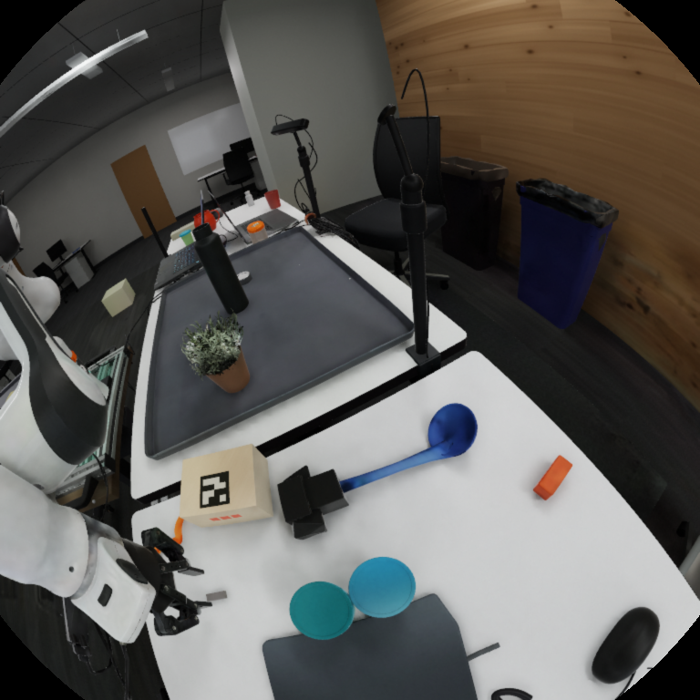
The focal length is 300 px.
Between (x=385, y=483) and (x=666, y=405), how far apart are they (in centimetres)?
171.9

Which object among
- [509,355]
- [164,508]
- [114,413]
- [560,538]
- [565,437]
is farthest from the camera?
[509,355]

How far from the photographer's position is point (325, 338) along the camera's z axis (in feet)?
2.133

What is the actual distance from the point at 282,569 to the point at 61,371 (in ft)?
1.206

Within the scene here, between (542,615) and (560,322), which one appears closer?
(542,615)

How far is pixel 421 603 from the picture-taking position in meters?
0.274

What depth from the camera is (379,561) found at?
0.274m

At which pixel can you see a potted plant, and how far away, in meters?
(212, 351), 0.502 meters

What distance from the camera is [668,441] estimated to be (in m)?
0.833

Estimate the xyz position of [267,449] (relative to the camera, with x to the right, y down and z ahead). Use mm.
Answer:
(-147, 178, 507)

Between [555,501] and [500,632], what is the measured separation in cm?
19.9

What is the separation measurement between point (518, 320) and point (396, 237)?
882 millimetres

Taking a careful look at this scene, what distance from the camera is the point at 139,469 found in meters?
0.485

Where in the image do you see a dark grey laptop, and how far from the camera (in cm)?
(274,223), 127.3 cm

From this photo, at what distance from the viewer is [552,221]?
3.936 ft

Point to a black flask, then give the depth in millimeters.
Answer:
(216, 259), 680 millimeters

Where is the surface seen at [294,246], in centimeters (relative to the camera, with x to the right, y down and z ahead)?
(-20.1, -37.7, 104.7)

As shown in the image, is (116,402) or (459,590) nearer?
(459,590)

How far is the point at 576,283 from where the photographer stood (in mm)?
1240

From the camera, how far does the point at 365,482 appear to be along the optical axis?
15.65 inches
